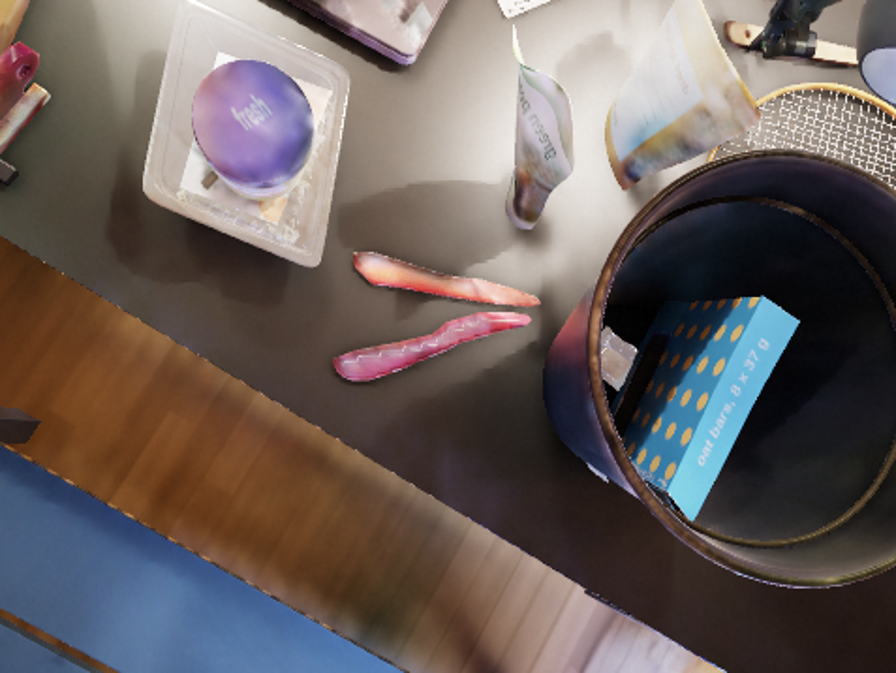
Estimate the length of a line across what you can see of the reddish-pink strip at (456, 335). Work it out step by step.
Physical span ~ 18.2 cm
Edges: (340, 372), (524, 315)
Span in the image = sqrt((524 - 340)**2 + (372 - 315)**2) = 193 px
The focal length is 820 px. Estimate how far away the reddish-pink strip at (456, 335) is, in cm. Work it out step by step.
Distance from the camera = focal length * physical span / span in the image = 820 * 18.2 / 193 = 77.3 cm
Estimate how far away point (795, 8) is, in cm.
71.6
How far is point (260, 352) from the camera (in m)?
0.733
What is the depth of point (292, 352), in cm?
73.8
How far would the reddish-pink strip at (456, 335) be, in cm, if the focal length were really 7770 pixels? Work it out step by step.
Distance from the camera = focal length * physical span / span in the image = 7770 * 18.2 / 193 = 732.7 cm
